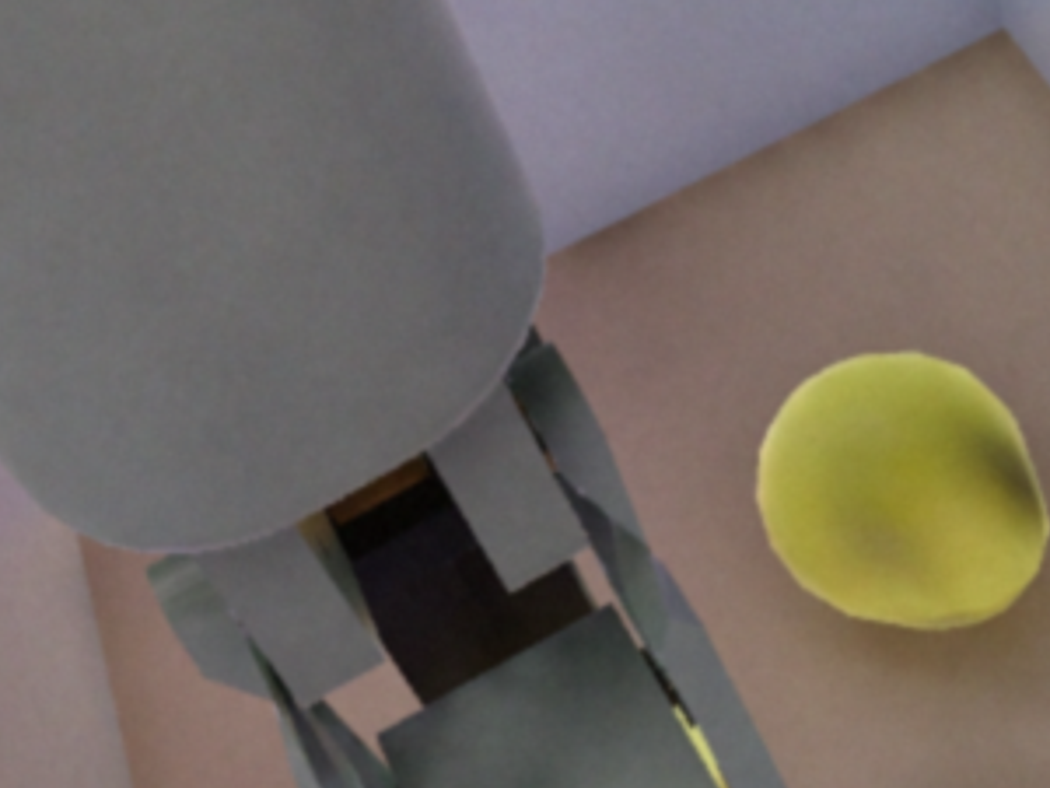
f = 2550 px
the jujube at pixel (x=894, y=520) est. width: 3.6cm
